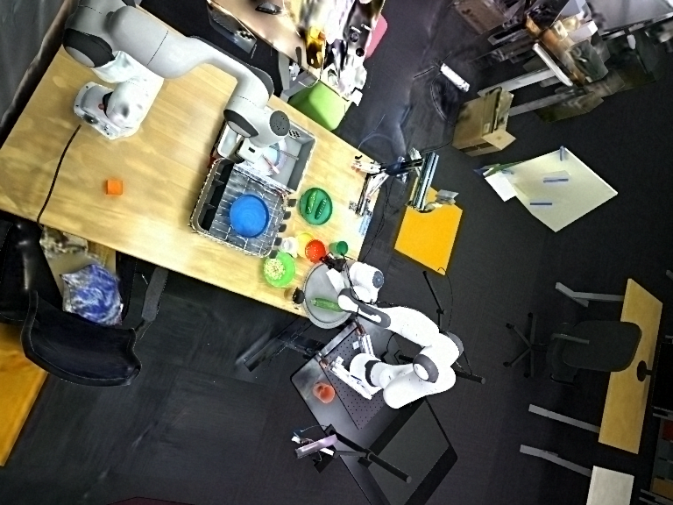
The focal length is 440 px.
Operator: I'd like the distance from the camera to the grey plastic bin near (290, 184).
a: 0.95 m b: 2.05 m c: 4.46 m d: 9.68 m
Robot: b
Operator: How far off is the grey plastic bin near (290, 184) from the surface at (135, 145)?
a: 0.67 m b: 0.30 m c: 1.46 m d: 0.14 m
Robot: a
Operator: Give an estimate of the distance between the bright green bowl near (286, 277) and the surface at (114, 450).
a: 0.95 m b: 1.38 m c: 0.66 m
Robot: b
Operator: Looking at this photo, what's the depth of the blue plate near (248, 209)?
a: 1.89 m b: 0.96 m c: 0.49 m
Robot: a
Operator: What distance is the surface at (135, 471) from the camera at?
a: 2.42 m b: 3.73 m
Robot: a
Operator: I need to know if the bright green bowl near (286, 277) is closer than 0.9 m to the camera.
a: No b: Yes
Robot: a
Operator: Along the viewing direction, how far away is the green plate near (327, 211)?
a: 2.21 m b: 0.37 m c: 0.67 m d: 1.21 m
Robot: a
